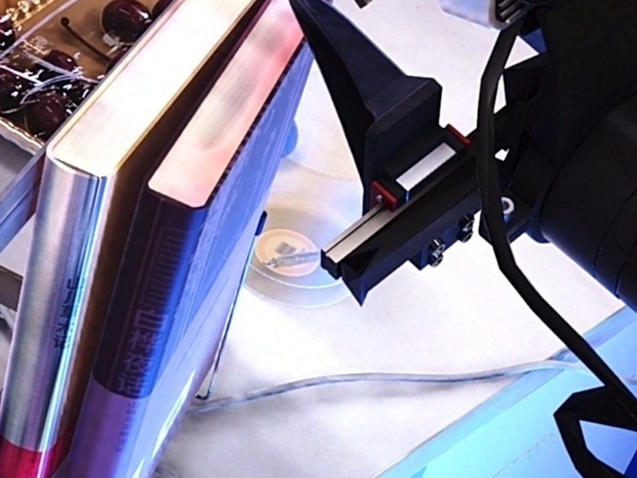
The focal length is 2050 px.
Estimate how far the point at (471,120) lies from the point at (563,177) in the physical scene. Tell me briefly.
Close to 54.1 centimetres.
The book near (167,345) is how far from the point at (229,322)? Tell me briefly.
approx 17.2 centimetres
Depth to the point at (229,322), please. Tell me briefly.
That's 89.7 centimetres.
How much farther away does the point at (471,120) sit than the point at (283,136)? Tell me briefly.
The point at (471,120) sits 32.1 centimetres further back.
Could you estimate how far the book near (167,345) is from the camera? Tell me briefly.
About 72.6 centimetres from the camera.
